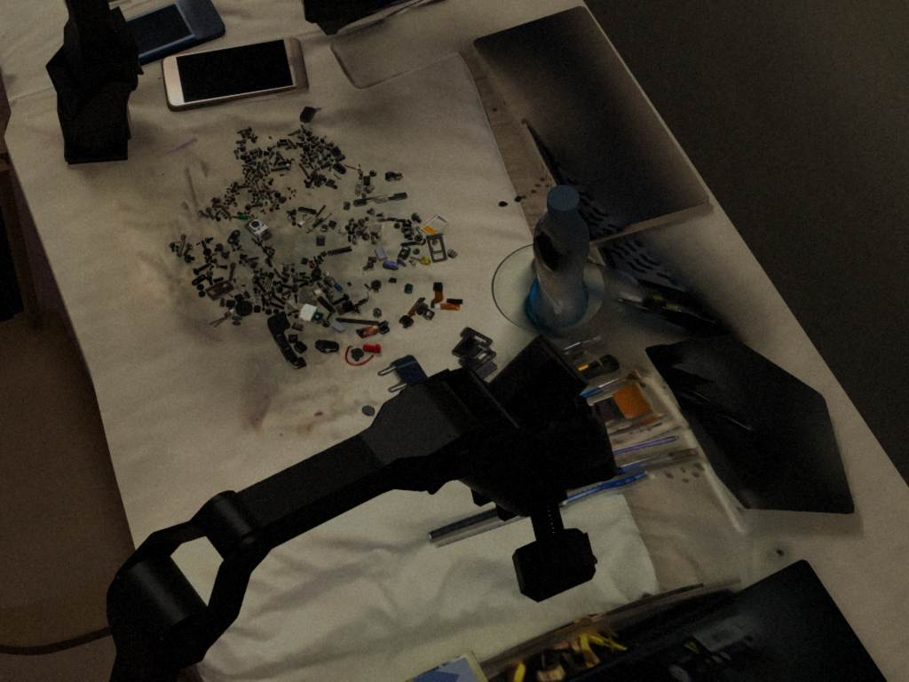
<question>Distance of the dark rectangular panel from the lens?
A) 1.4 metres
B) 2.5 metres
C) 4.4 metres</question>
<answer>B) 2.5 metres</answer>
